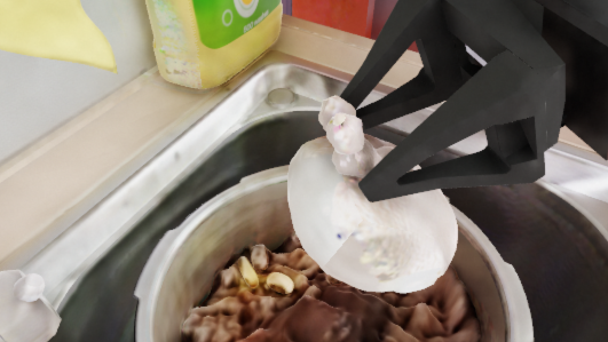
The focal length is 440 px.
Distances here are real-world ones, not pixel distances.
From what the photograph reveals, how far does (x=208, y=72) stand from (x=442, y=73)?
0.240 meters

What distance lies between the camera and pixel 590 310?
1.132 ft

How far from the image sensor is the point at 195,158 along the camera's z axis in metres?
0.389

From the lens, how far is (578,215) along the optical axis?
35.2cm

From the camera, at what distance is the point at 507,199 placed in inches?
15.61

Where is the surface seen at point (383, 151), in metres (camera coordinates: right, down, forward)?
(0.040, -0.010, 0.222)

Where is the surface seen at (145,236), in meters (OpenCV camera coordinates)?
(-0.127, 0.052, 0.361)

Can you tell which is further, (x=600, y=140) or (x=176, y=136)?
(x=176, y=136)

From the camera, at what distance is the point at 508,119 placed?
0.521 ft

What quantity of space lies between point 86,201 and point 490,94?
0.282 m

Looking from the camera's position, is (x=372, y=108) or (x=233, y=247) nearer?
(x=372, y=108)

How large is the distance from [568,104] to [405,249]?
9.5cm

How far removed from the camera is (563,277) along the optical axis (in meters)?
0.380

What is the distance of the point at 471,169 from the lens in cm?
19.2

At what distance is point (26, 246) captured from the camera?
0.296 m

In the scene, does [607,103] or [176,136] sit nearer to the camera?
[607,103]

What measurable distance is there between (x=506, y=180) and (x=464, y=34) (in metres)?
0.067
